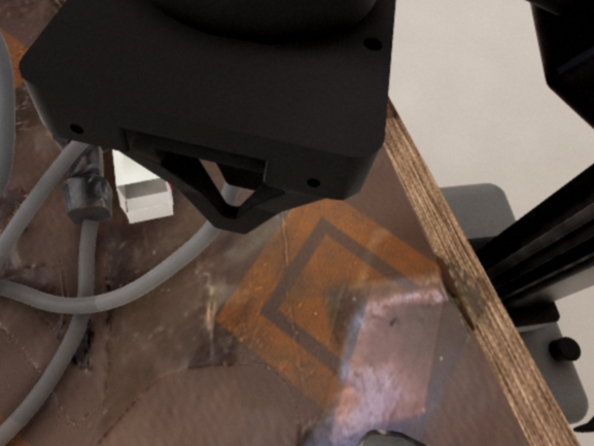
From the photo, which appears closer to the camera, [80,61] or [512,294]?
[80,61]

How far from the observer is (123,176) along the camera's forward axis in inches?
10.41

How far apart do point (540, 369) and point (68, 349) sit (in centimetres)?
80.4

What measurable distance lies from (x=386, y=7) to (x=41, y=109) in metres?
0.074

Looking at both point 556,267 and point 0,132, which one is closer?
point 0,132

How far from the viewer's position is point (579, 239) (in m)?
0.551

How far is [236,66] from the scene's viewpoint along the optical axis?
8.2cm

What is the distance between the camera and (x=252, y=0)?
7.8 cm

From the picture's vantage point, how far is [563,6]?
9.3 cm

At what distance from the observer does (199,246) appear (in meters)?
0.215

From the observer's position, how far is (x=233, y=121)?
7.5cm

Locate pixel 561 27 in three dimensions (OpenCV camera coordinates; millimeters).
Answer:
(55, -41, 95)

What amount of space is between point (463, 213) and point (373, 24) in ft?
2.865

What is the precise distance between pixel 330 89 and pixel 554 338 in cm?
89.6

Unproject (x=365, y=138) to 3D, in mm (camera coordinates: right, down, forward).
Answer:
(12, -15, 77)

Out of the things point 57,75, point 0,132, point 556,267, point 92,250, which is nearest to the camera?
point 57,75

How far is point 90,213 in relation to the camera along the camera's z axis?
25.1cm

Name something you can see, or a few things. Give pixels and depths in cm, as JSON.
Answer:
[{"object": "grey power cord", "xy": [89, 193], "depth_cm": 25.0}]
